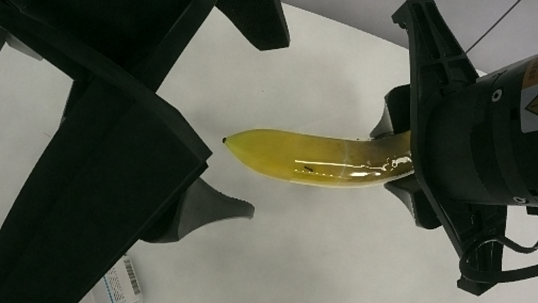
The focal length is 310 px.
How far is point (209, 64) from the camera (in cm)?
34.4
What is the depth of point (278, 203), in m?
0.29
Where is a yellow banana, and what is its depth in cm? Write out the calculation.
Location: (357, 158)
Opposite edges: (318, 135), (318, 185)
Span in the image = 185 - 135 = 50 px
Physical span ≈ 3.3 cm
Distance = focal length · physical span / span in the image = 310 · 3.3 / 50 = 20.5 cm
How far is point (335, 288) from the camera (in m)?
0.27
